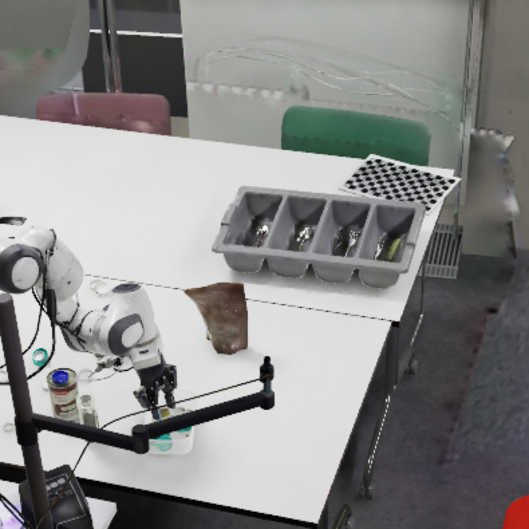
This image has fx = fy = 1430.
please estimate depth for the dark brown pouch About 3.60 meters.
I'm curious how long the grey cutlery tray near (281, 247) is. About 0.53 meters.
